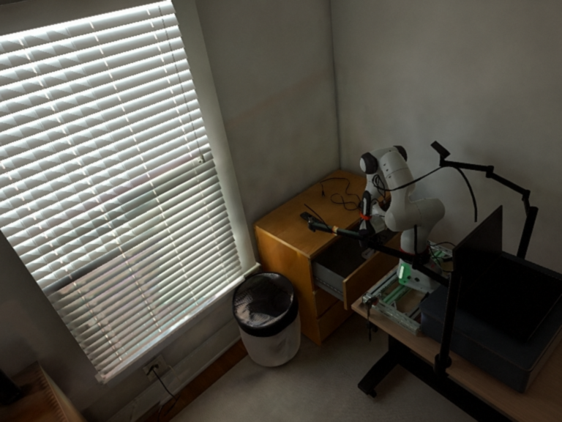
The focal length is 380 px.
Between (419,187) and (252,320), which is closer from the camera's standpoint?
(252,320)

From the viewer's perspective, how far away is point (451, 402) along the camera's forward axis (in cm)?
202.5

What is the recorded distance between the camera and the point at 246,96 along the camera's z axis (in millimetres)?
2009

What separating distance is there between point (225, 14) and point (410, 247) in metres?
1.349

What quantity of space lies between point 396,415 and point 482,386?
2.629 feet

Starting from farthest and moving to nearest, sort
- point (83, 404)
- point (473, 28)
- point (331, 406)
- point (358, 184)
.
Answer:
point (358, 184) > point (331, 406) > point (83, 404) > point (473, 28)

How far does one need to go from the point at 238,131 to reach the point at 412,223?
1.017 meters

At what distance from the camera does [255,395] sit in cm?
220.9

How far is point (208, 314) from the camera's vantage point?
2324 mm

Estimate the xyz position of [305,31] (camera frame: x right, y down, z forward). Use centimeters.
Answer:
(13.8, -101.0, 215.3)

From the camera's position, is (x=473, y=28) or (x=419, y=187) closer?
(x=473, y=28)

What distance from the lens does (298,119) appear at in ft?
7.674

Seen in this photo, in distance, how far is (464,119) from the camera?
1.949 meters

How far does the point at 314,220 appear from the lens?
220.1 cm

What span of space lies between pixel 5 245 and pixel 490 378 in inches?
72.84

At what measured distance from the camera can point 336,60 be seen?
2380mm

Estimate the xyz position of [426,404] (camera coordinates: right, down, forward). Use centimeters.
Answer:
(77.2, 102.8, 203.3)
